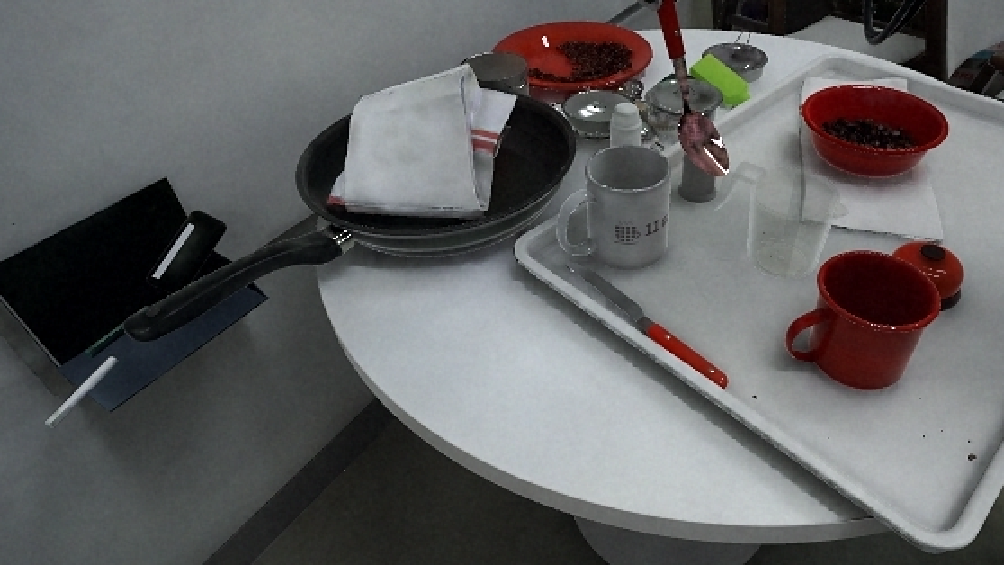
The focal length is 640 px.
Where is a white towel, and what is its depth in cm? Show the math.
Location: (387, 171)
Edge pixels: (351, 123), (492, 159)
Span in pixels = √((492 − 351)² + (159 − 123)²) = 146 px
Real span ≈ 17.0 cm
Depth = focal length × real span / span in pixels = 640 × 17.0 / 146 = 74.5 cm
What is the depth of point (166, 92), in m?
0.77
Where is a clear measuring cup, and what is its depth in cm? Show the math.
Location: (799, 206)
Edge pixels: (721, 180), (824, 243)
Span in pixels = √((824 − 721)² + (243 − 180)²) = 121 px
Real span ≈ 11.6 cm
Depth = focal length × real span / span in pixels = 640 × 11.6 / 121 = 61.4 cm
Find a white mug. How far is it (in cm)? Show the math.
Location: (625, 175)
Edge pixels: (609, 266), (617, 145)
Span in pixels = √((617 − 609)² + (266 − 145)²) = 121 px
Real span ≈ 12.1 cm
Depth = focal length × real span / span in pixels = 640 × 12.1 / 121 = 64.0 cm
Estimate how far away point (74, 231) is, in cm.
72.9
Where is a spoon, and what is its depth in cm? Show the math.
Location: (693, 128)
Edge pixels: (657, 9), (712, 176)
Span in pixels = √((712 − 657)² + (176 − 9)²) = 176 px
Real span ≈ 14.2 cm
Depth = focal length × real span / span in pixels = 640 × 14.2 / 176 = 51.6 cm
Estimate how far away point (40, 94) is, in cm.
66.4
